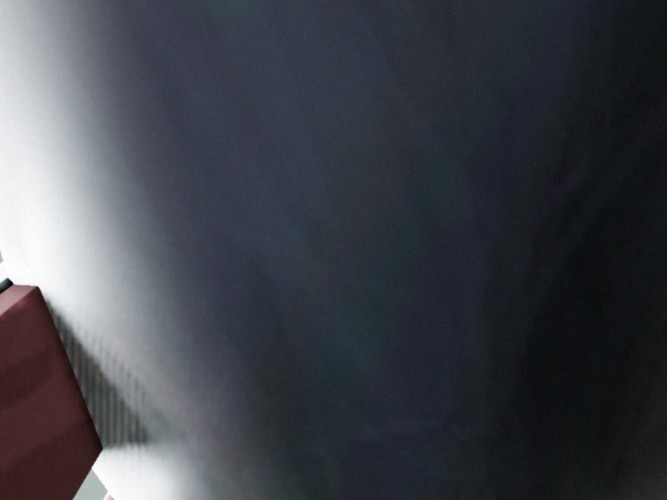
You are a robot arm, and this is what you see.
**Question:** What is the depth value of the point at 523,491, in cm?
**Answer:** 4.8

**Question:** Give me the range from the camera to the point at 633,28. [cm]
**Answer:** 3.2

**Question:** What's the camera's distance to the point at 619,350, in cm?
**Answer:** 4.1

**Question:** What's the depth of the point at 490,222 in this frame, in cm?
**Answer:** 3.9

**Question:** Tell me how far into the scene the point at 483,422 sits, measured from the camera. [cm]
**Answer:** 4.7

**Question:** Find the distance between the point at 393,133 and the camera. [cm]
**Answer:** 3.9

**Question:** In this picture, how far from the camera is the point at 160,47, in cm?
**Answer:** 4.1

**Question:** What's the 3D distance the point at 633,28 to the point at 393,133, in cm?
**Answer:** 1.7

